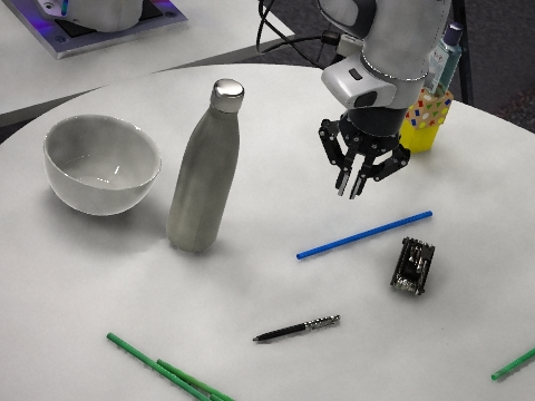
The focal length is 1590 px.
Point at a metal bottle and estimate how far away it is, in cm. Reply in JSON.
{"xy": [206, 197], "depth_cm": 201.4}
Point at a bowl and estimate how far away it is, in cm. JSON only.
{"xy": [116, 168], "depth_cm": 213.9}
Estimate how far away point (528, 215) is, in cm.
234.6
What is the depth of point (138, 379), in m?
1.890
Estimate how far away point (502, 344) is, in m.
2.113
